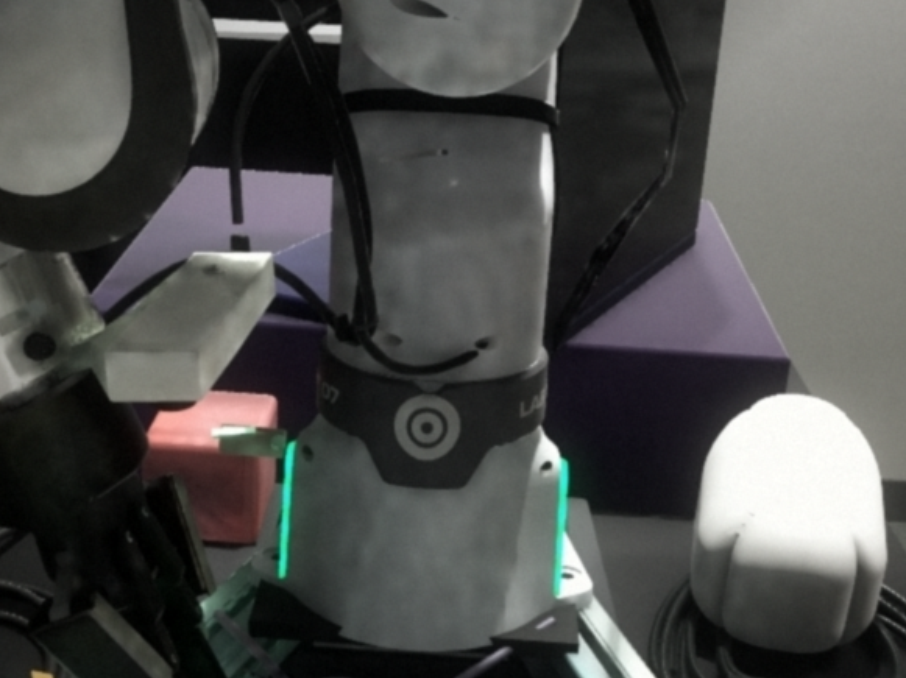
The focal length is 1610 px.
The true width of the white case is 10.8 centimeters.
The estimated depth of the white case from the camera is 92.3 centimeters.
